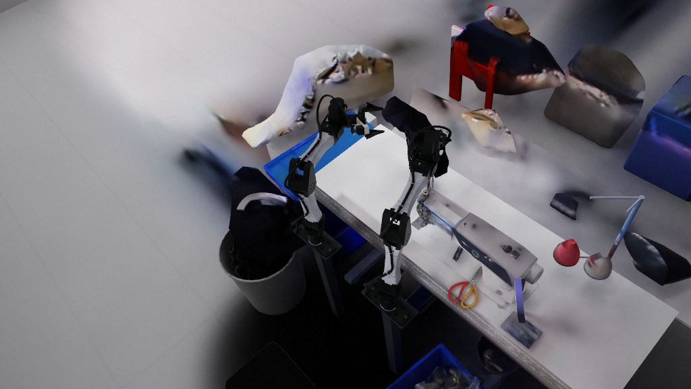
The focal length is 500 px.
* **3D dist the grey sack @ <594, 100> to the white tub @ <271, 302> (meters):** 2.32
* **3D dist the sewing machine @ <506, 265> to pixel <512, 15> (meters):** 1.82
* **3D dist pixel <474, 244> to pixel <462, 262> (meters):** 0.22
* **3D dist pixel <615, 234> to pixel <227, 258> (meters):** 1.88
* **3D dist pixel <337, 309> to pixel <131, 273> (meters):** 1.35
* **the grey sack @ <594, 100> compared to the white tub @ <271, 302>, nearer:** white tub
